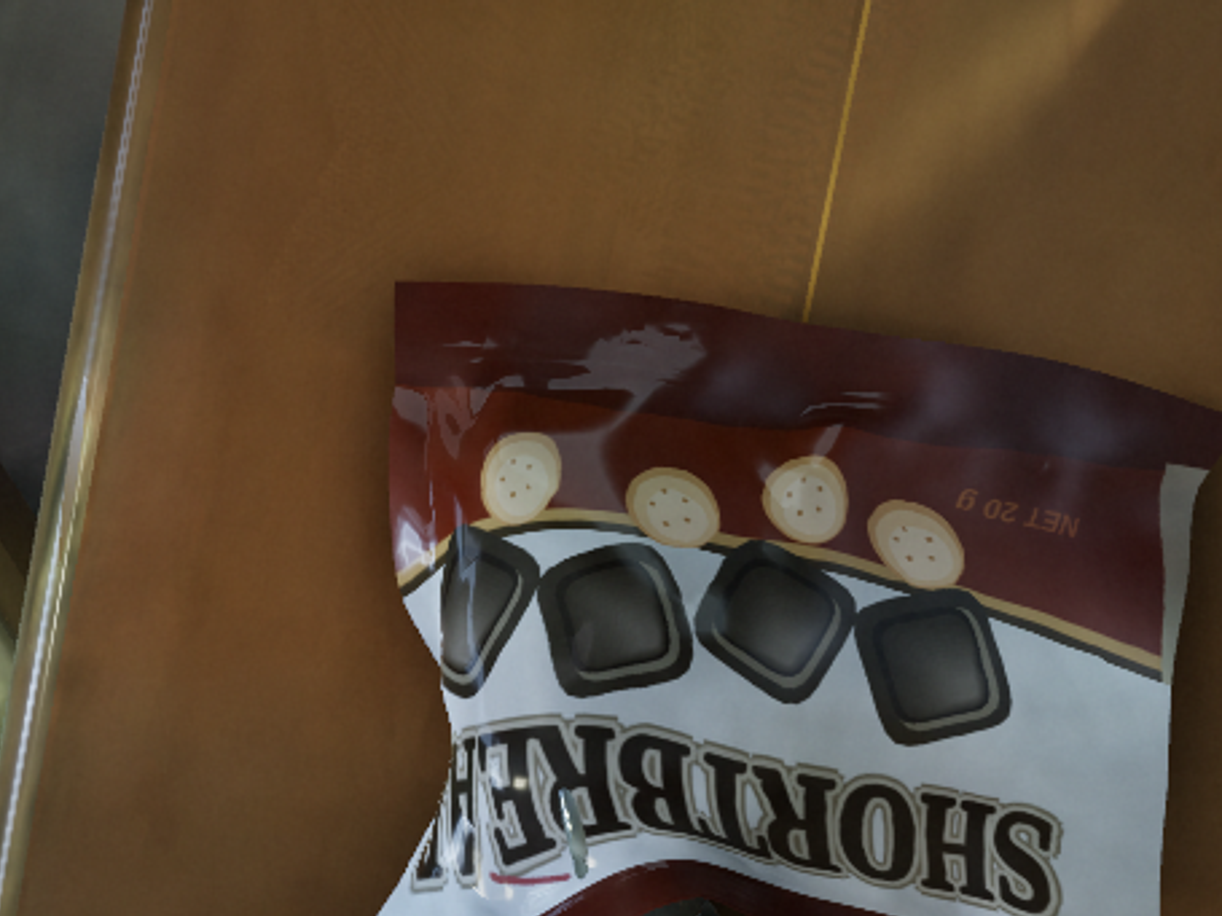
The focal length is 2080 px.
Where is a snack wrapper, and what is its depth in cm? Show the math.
Pixel: (694, 538)
Edge pixels: (435, 659), (1170, 705)
Size in the image = sqrt((1170 - 435)^2 + (705 - 659)^2) = 736 px
Physical size: about 8.2 cm
Distance = focal length * physical size / size in the image = 2080 * 8.2 / 736 = 23.2 cm
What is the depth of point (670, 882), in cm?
21.2
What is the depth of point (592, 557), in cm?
22.7
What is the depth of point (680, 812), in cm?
21.7
